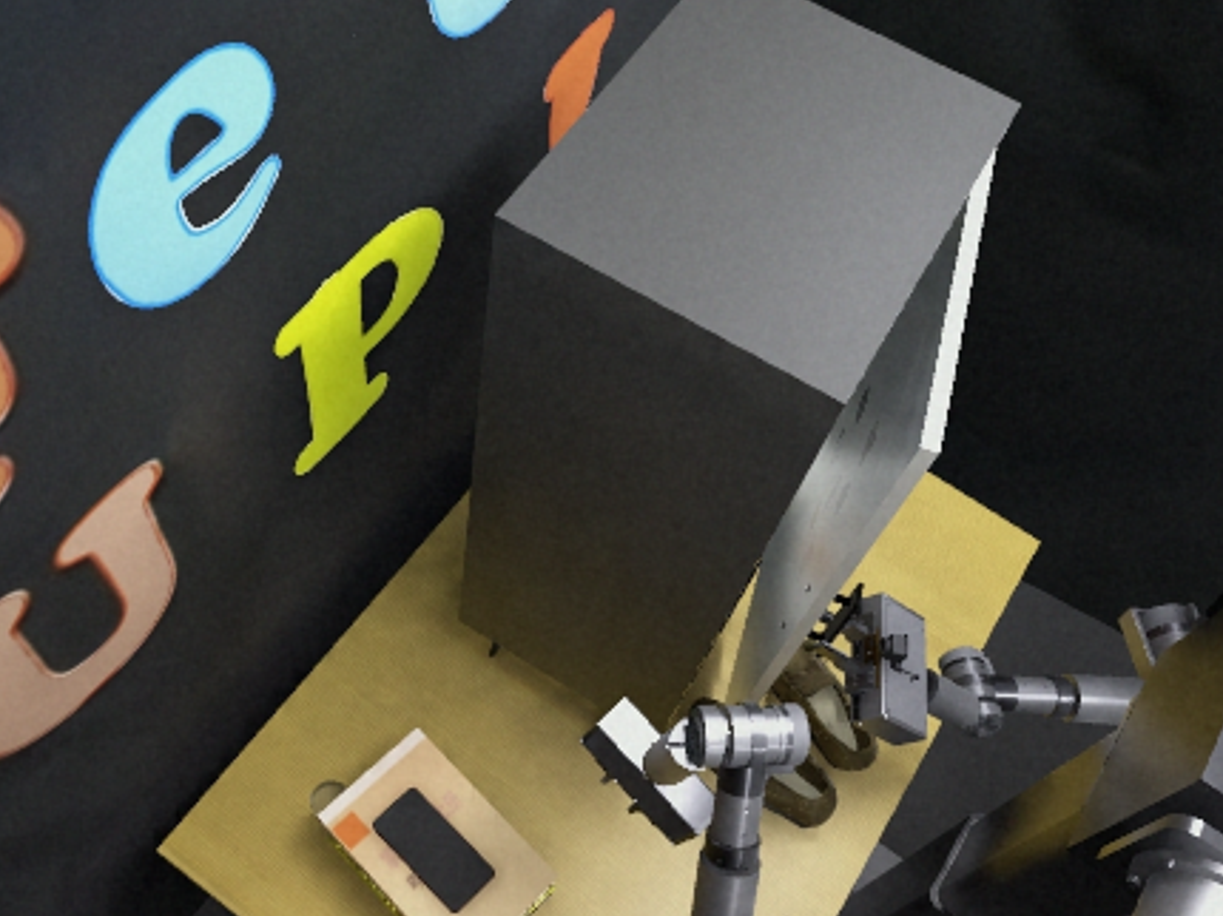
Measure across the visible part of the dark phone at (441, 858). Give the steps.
True size ≈ 15.5 cm
Opposite edges: (391, 805), (476, 895)
Size in the image = √((476 − 391)² + (895 − 805)²) = 124 px
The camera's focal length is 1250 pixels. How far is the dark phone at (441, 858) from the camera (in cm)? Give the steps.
Distance from the camera = focal length × true size ÷ size in the image = 1250 × 15.5 ÷ 124 = 156.2 cm
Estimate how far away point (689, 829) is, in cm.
126.2
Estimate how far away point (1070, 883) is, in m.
1.471
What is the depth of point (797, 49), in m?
1.144
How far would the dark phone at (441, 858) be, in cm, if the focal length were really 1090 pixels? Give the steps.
Distance from the camera = focal length × true size ÷ size in the image = 1090 × 15.5 ÷ 124 = 136.2 cm
